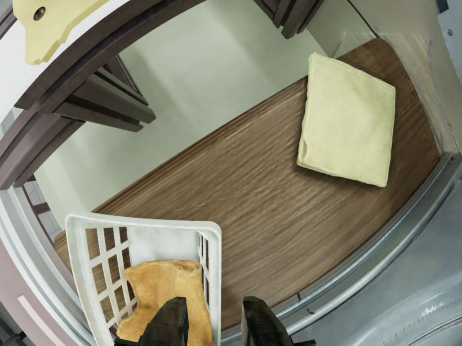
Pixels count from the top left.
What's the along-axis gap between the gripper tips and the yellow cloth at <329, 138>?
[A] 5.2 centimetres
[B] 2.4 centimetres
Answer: [A]
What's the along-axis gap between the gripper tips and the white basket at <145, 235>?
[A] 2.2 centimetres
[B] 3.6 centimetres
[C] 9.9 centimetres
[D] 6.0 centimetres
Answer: [D]
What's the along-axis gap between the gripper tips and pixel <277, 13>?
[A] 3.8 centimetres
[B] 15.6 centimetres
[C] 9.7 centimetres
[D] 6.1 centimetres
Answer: [B]
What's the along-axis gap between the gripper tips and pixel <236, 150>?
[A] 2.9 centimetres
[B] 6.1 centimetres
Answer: [B]
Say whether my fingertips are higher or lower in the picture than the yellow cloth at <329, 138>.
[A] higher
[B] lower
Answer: [B]
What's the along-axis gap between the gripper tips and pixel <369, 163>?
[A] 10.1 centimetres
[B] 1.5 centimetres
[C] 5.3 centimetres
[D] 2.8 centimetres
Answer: [C]
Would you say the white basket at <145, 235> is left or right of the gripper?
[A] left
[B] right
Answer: [A]
